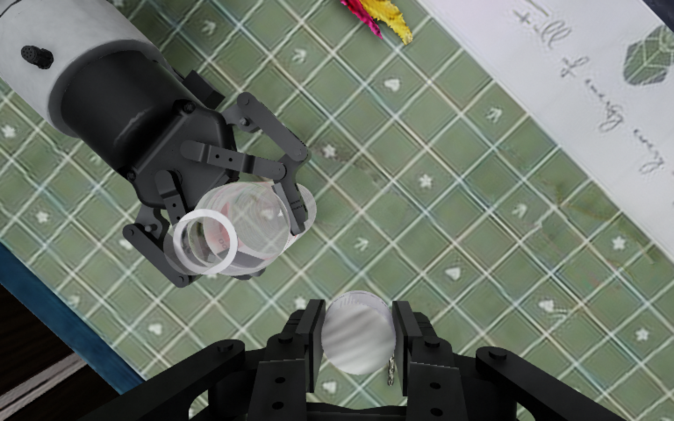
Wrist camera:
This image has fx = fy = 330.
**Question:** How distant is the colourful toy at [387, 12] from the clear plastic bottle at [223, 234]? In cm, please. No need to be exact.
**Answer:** 30 cm

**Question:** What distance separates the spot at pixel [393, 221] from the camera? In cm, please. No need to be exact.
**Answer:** 37 cm

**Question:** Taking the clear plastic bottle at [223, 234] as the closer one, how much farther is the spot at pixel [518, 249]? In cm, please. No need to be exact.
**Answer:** 20 cm

